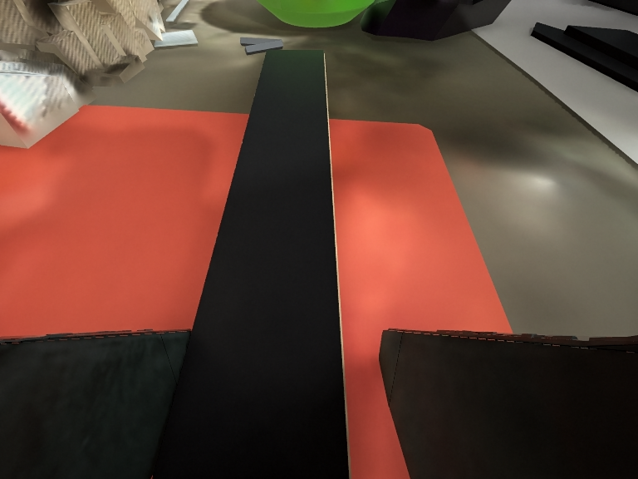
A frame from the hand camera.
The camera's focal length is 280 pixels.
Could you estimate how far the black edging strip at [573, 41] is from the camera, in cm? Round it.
23 cm
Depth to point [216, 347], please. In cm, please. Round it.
7 cm
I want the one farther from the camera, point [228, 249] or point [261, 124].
Point [261, 124]
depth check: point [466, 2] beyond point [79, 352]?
Yes
